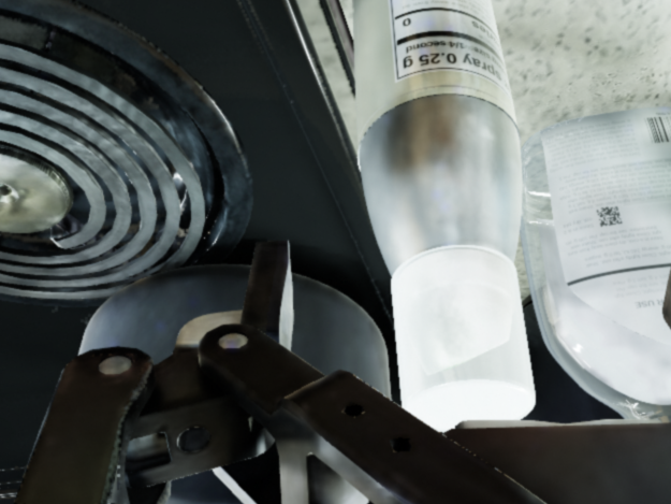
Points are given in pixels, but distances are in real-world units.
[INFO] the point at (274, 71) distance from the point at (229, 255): 13.7 centimeters.
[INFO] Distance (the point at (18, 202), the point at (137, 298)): 7.4 centimeters.
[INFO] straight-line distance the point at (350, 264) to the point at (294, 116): 11.9 centimeters.
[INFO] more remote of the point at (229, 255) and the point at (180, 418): The point at (229, 255).
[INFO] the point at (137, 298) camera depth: 37.0 centimeters.
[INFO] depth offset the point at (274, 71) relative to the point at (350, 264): -11.6 centimeters.
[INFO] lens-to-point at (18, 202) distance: 34.9 centimeters.
